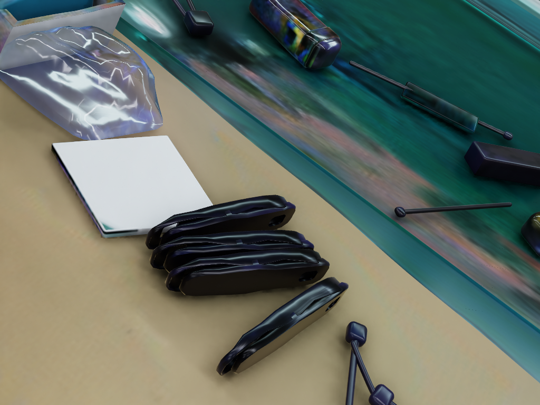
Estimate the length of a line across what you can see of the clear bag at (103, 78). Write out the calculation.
Real span ≈ 9.1 cm
Opposite edges: (17, 94), (150, 70)
Span in pixels = √((150 - 17)² + (94 - 70)²) = 135 px
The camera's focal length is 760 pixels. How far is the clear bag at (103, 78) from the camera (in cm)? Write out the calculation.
Distance from the camera = focal length × real span / span in pixels = 760 × 9.1 / 135 = 51.2 cm
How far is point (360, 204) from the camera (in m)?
0.58
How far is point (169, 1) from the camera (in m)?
0.68
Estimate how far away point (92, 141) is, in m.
0.51
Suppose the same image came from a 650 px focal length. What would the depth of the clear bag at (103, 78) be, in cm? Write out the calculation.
Distance from the camera = focal length × real span / span in pixels = 650 × 9.1 / 135 = 43.8 cm
